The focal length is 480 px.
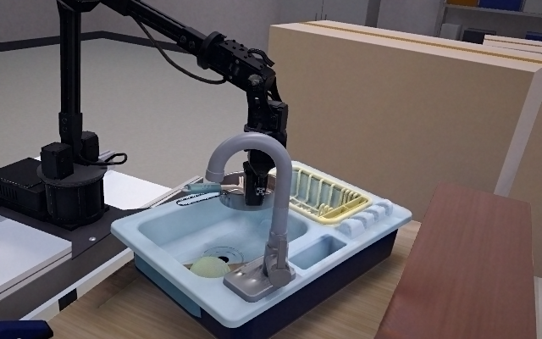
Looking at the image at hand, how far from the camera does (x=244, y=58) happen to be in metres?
0.587

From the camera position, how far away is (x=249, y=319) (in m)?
0.527

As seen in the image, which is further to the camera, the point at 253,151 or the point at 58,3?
the point at 58,3

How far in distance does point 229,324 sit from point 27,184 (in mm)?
452

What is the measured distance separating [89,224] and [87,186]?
0.065 metres

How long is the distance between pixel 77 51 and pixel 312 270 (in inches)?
17.80

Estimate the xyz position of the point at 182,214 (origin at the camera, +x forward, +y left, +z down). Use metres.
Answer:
(0.734, 0.136, 0.070)

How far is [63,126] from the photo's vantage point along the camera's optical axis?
0.725 metres

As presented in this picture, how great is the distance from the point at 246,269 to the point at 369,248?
0.706 feet

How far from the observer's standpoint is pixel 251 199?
655 millimetres

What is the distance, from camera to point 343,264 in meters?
0.661

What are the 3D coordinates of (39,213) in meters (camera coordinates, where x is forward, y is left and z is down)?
(0.765, 0.371, 0.071)

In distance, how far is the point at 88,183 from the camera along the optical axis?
743 millimetres

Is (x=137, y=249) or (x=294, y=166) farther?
(x=294, y=166)

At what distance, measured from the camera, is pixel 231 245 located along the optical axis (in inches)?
29.38

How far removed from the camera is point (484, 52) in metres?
1.337

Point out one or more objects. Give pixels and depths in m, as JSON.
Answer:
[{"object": "yellow basket", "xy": [338, 212], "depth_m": 0.758}]

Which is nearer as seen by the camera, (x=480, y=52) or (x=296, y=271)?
(x=296, y=271)
